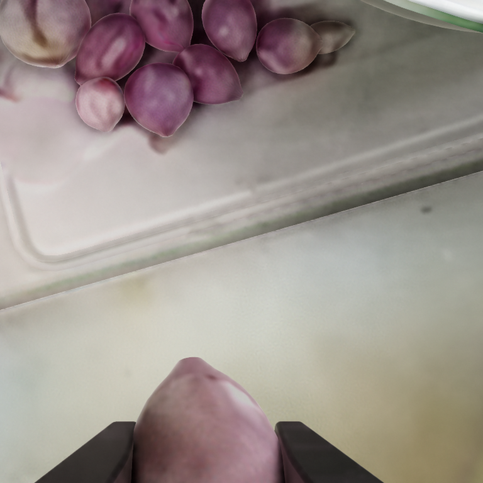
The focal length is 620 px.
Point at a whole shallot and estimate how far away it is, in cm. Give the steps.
Pixel: (231, 34)
Edges: (205, 30), (257, 30)
Size in pixels = 257 - 205 = 52 px
Physical size ≈ 2.0 cm
Distance from the camera = focal length · physical size / size in pixels = 620 · 2.0 / 52 = 23.8 cm
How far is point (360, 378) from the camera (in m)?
0.209
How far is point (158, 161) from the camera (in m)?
0.240
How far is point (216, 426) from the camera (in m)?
0.083
